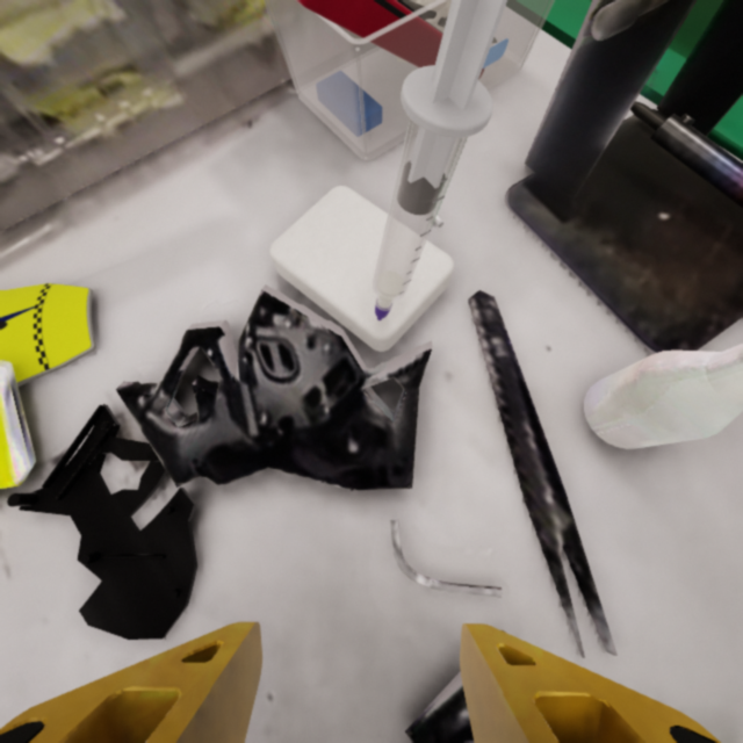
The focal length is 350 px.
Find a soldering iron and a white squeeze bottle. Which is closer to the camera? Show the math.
Soldering iron: at (729, 167), depth ~ 14.0 cm
White squeeze bottle: at (665, 388), depth ~ 10.0 cm
Comparison: 10.0 < 14.0
Answer: white squeeze bottle
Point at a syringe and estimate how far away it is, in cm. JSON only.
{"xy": [435, 136], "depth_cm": 6.0}
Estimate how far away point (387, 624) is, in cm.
11.6
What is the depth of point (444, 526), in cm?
12.5
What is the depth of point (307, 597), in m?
0.119
